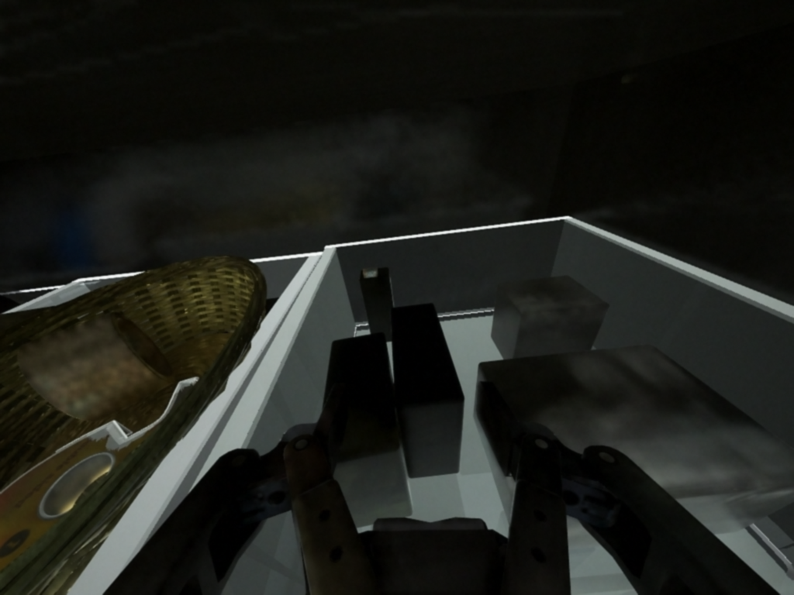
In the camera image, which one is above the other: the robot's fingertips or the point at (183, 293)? the point at (183, 293)
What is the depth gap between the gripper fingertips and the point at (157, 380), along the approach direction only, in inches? 0.8 inches
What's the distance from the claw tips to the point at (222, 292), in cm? 20.1 centimeters
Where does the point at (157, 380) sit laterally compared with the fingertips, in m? 0.165 meters to the left
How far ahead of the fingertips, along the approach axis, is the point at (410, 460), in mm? 15 millimeters
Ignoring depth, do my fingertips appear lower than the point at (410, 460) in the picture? no
